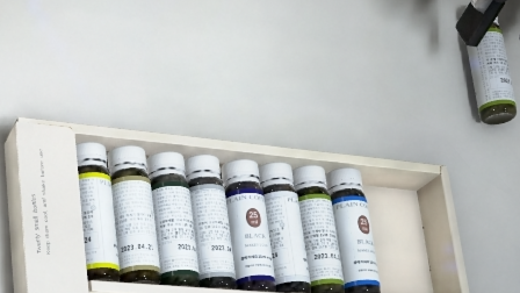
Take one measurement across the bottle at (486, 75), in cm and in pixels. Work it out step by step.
Physical size ~ 2.4 cm
Edge pixels: (472, 78), (509, 71)
Size in the image = sqrt((509 - 472)**2 + (78 - 71)**2) = 38 px
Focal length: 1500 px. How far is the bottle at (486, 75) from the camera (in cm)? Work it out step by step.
Depth = focal length * physical size / size in the image = 1500 * 2.4 / 38 = 94.7 cm
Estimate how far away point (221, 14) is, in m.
0.93
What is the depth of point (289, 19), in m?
0.95
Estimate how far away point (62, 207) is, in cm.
80.5
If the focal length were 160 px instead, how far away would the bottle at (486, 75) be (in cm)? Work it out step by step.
Depth = focal length * physical size / size in the image = 160 * 2.4 / 38 = 10.1 cm
